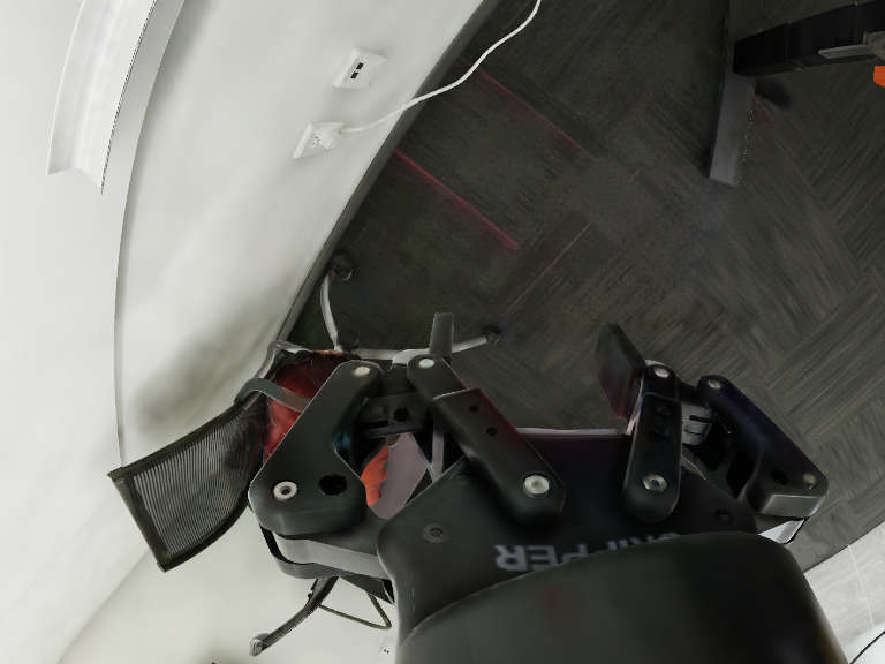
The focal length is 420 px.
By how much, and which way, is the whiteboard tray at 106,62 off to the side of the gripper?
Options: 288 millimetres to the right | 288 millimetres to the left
288 millimetres to the left
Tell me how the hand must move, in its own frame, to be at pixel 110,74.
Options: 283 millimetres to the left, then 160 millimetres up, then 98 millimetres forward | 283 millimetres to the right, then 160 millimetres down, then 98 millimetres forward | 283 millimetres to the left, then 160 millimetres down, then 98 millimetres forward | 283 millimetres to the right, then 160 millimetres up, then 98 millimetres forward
283 millimetres to the left, then 160 millimetres up, then 98 millimetres forward
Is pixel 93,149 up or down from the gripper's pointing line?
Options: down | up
up
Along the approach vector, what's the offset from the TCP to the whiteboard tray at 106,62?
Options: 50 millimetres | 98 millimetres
98 millimetres
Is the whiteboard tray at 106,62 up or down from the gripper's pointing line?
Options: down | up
up
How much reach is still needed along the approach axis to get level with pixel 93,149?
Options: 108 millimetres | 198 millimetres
108 millimetres
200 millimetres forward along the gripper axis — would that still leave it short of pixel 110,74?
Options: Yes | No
No
